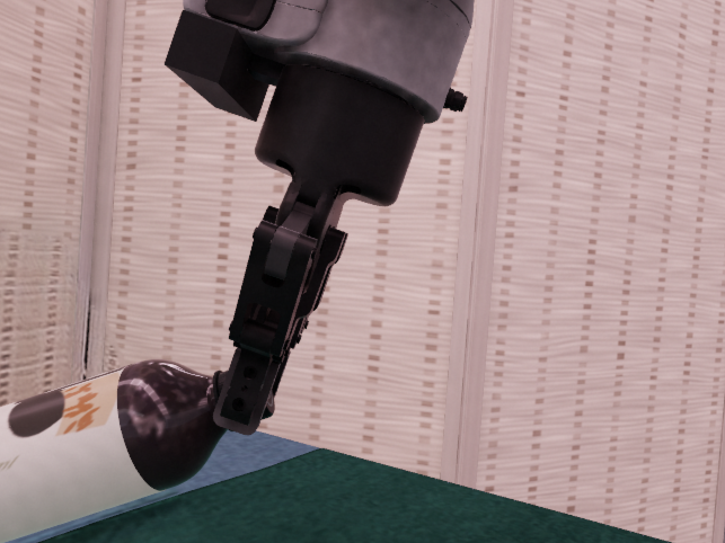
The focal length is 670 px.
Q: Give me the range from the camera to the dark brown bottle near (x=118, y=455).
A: approximately 0.312 m
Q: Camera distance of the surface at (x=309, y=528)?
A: approximately 0.494 m
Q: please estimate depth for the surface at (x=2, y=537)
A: approximately 0.329 m
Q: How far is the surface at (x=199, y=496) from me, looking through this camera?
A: approximately 0.541 m
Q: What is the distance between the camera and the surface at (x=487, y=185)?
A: approximately 0.777 m
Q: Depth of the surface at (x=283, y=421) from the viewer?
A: approximately 0.838 m
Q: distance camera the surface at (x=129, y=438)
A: approximately 0.312 m
